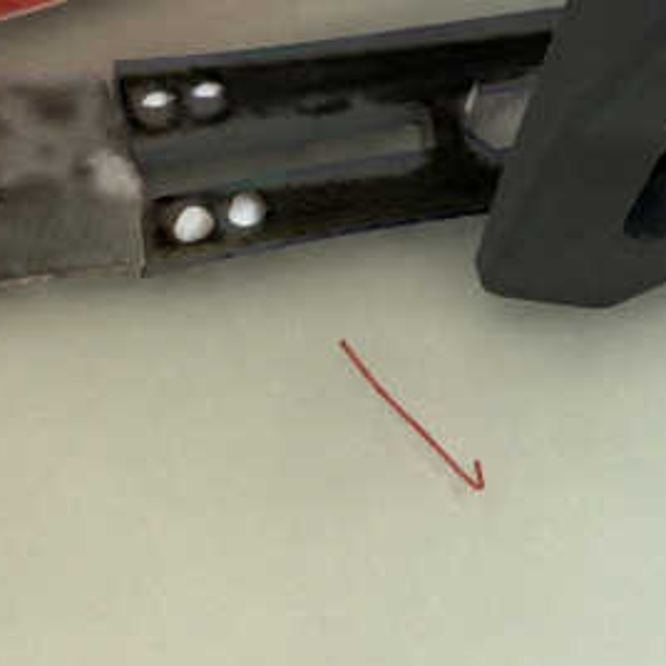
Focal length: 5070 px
### please estimate depth for the surface at (575,319)
(Unit: cm) Reply in plain English.
Relative to the camera, the surface at (575,319) sits at a depth of 46.2 cm.

### Along the viewing direction, how far away is the small black thread snips near (247,100)? (Unit: cm) Reply in plain English.
The distance between the lens and the small black thread snips near (247,100) is 46.5 cm.

### Depth of the surface at (127,647) from the viewer? (Unit: cm) Reply in plain English.
From the look of it, the surface at (127,647) is 43.6 cm from the camera.

### I need to know if the surface at (152,386) is closer than 25 cm to the camera.
no

### Give me the depth of the surface at (463,453). (Unit: cm) Reply in plain English.
The surface at (463,453) appears at a camera distance of 45.2 cm.

### Distance of the surface at (254,560) from the lens? (Unit: cm) Reply in plain English.
From the viewpoint of this photo, the surface at (254,560) is 44.3 cm away.

### The surface at (540,123) — depth? (Unit: cm) Reply in plain English.
Relative to the camera, the surface at (540,123) sits at a depth of 43.1 cm.

